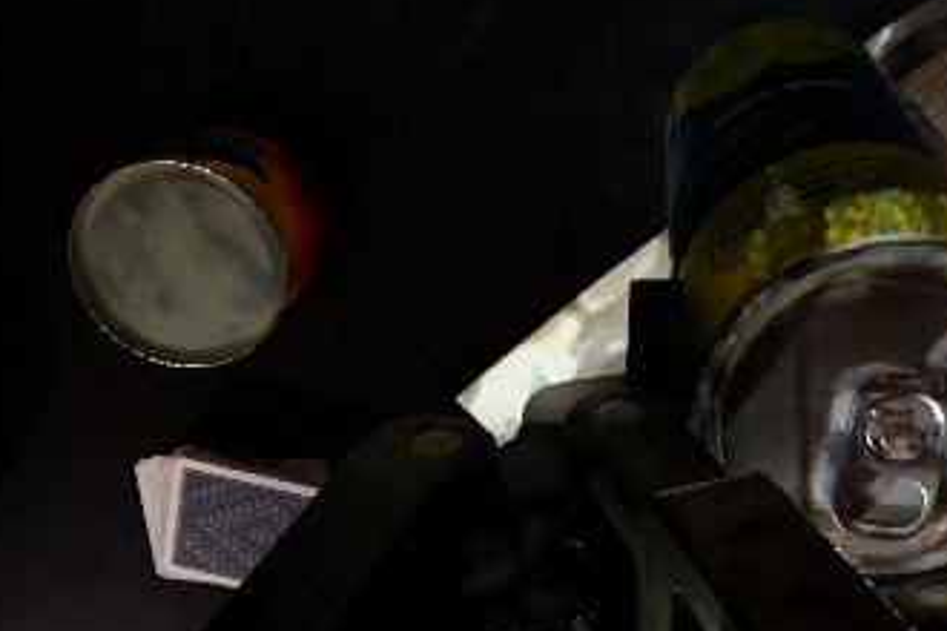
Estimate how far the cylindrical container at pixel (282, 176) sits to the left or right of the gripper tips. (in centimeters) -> 18.0 left
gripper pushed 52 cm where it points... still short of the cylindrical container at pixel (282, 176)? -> no
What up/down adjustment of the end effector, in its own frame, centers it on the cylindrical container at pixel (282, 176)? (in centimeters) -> 6.6 down
